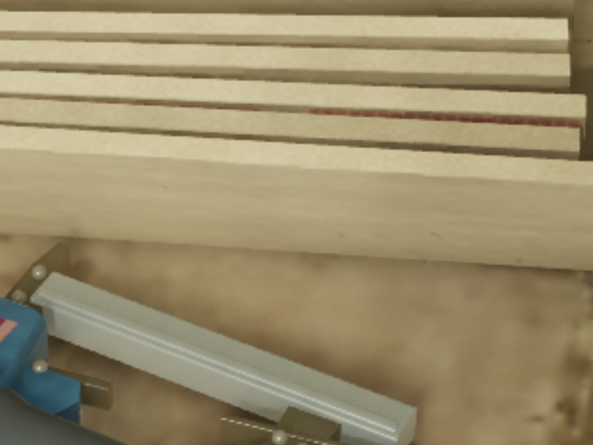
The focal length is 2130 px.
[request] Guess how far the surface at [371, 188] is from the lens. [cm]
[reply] 91.4 centimetres
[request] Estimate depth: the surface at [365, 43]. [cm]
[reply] 96.3 centimetres
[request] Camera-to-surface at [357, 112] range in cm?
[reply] 93.3 centimetres
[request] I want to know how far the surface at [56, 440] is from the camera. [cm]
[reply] 83.9 centimetres
